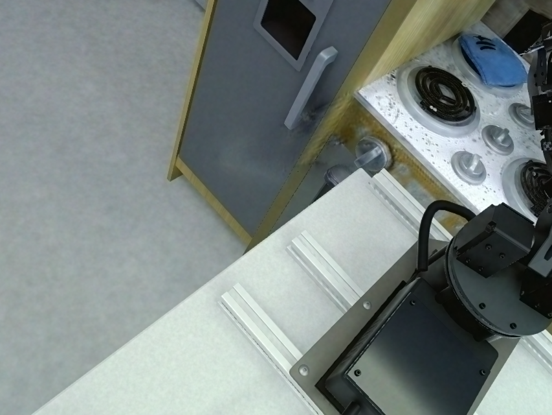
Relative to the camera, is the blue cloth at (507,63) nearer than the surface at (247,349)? no
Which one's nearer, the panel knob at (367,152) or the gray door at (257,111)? Between the panel knob at (367,152) and the gray door at (257,111), the one more in the foreground is the panel knob.
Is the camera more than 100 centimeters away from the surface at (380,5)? no
